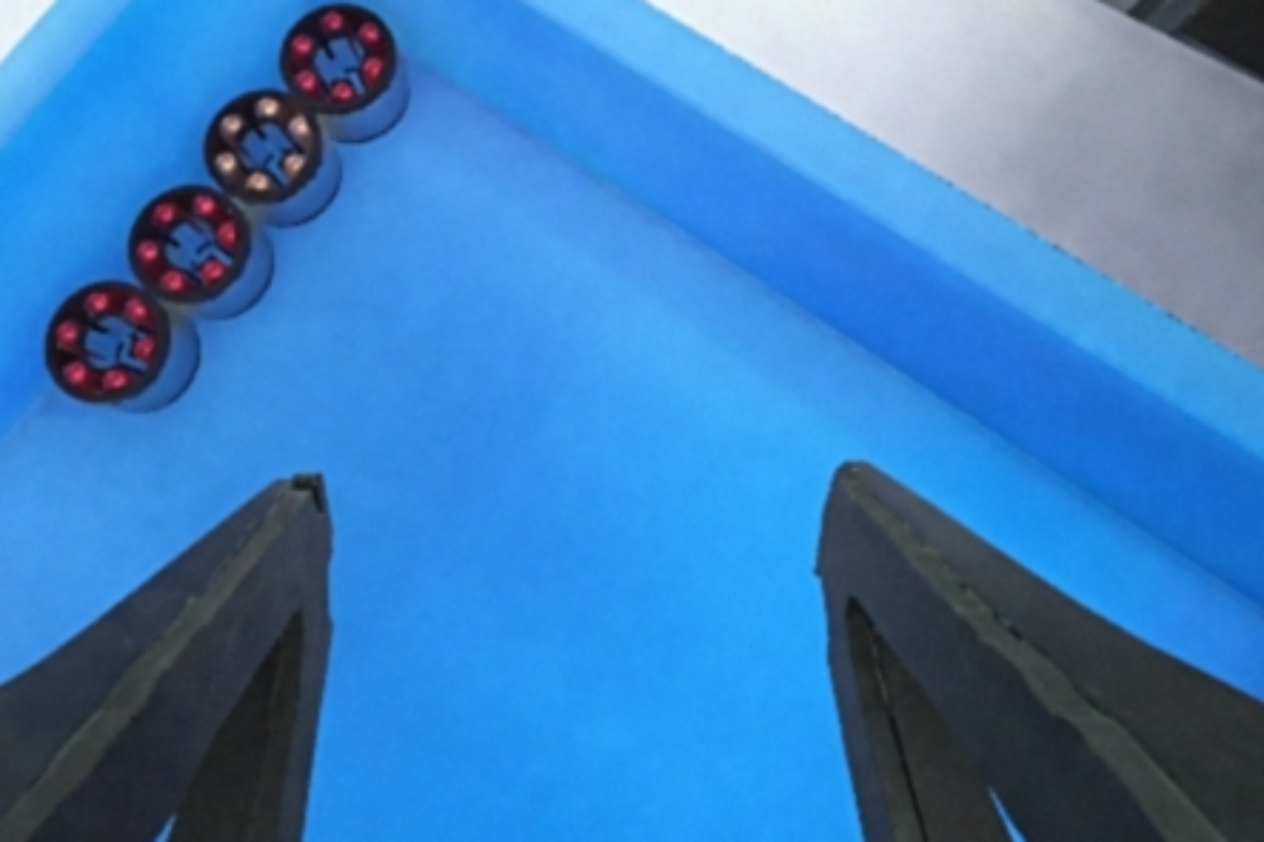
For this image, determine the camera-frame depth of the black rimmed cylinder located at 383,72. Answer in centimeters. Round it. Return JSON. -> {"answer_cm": 27}
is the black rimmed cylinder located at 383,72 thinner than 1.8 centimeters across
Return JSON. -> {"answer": false}
